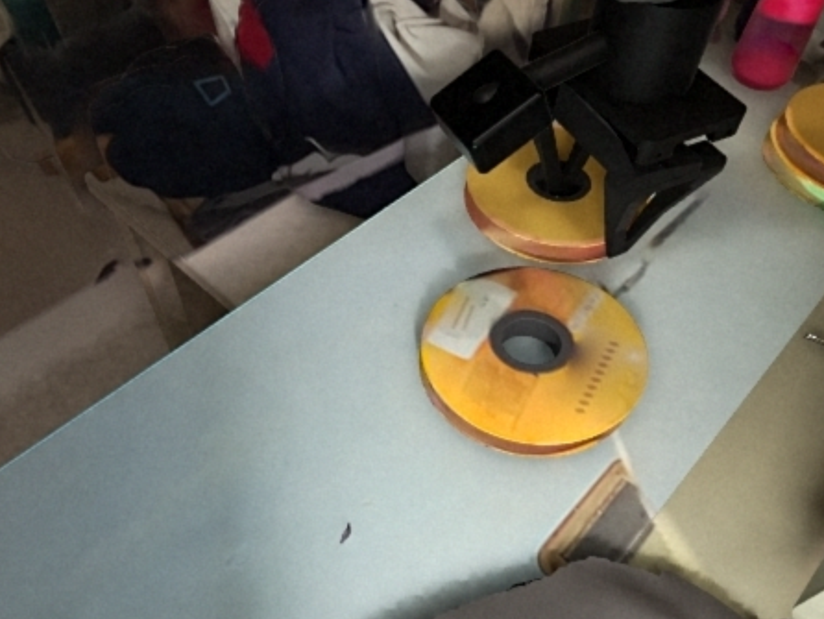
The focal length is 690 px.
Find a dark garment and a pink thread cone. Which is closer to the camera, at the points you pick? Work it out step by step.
Dark garment: pixel (189, 104), depth ~ 89.2 cm
Pink thread cone: pixel (762, 50), depth ~ 53.1 cm
Depths: 53.1 < 89.2
Answer: pink thread cone
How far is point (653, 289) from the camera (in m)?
0.42
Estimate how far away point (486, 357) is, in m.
0.36
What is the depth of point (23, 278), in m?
1.42
